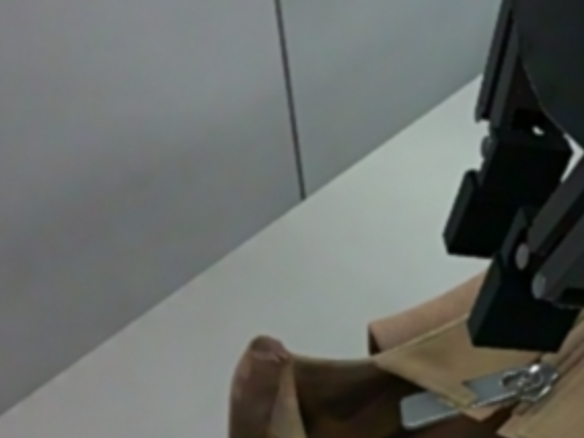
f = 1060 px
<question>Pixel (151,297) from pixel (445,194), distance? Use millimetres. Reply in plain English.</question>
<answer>The segment joining pixel (151,297) and pixel (445,194) has a length of 176 millimeters.</answer>
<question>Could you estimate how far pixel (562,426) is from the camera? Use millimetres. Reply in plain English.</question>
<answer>Pixel (562,426) has a depth from the camera of 234 millimeters.</answer>
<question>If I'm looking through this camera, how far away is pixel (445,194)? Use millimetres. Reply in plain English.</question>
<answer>From the viewpoint of this photo, pixel (445,194) is 611 millimeters away.</answer>
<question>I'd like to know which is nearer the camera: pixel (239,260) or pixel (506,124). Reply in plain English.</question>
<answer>Looking at pixel (239,260) and pixel (506,124), what sits nearer the lens is pixel (506,124).</answer>
